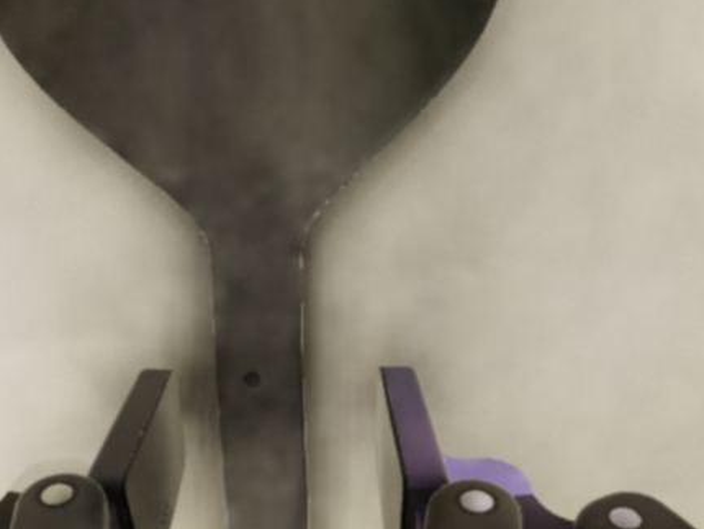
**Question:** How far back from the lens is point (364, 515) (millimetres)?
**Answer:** approx. 131 millimetres

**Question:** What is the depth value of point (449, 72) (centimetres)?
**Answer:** approx. 8.2 centimetres

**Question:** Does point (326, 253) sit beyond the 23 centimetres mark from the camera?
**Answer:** no

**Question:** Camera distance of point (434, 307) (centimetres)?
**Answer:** approx. 11.7 centimetres

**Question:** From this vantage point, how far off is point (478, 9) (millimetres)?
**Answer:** approx. 76 millimetres

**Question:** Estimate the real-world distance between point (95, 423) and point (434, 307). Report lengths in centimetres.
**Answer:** approx. 7.5 centimetres

